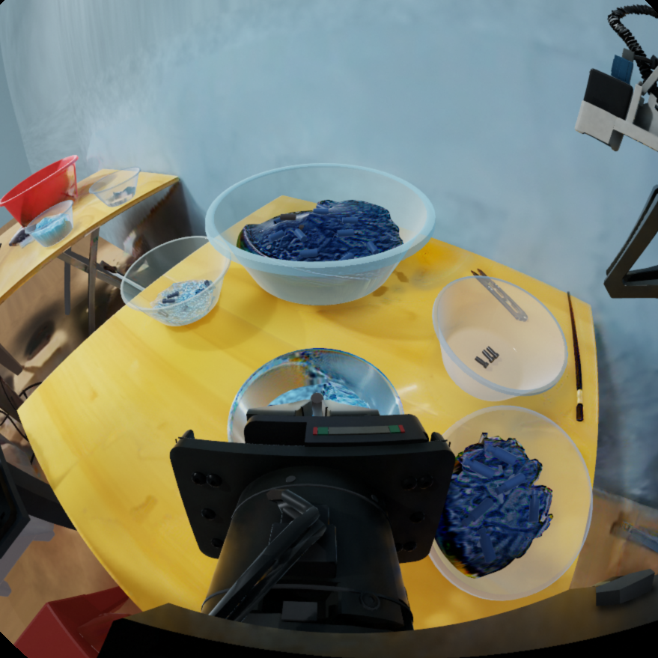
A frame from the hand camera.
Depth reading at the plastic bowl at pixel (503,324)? about 32.4 centimeters
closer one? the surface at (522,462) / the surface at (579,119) the surface at (579,119)
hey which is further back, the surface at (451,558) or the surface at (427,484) the surface at (451,558)
